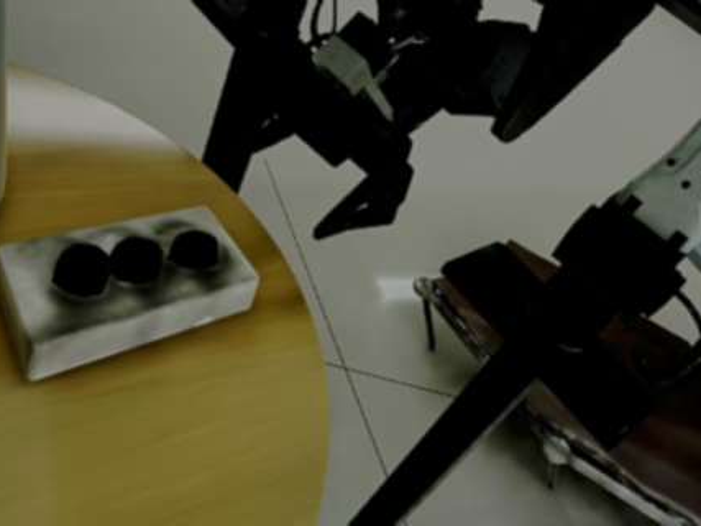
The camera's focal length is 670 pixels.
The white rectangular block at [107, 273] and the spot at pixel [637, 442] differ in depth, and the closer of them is the white rectangular block at [107, 273].
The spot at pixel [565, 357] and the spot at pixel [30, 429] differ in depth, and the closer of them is the spot at pixel [30, 429].
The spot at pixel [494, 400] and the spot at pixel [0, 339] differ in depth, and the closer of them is the spot at pixel [0, 339].
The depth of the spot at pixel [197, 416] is 42.5 cm.
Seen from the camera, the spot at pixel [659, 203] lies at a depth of 46.7 cm.
